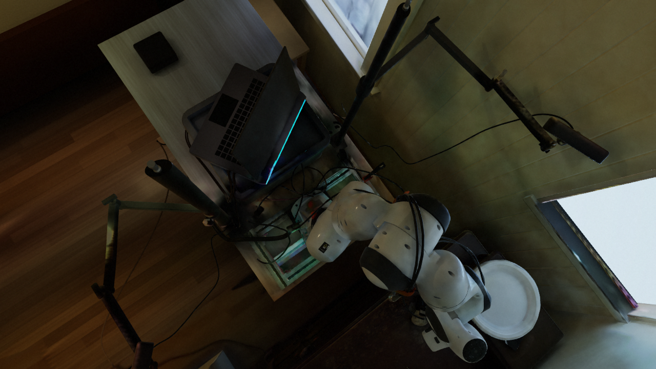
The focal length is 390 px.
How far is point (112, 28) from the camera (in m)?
1.966
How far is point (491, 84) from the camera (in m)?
1.065
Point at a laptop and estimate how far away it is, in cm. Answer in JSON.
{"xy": [257, 116], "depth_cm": 107.7}
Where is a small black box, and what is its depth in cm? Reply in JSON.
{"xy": [157, 47], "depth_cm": 147.8}
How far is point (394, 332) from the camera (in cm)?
141.1
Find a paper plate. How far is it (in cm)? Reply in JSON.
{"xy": [504, 287], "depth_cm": 134.9}
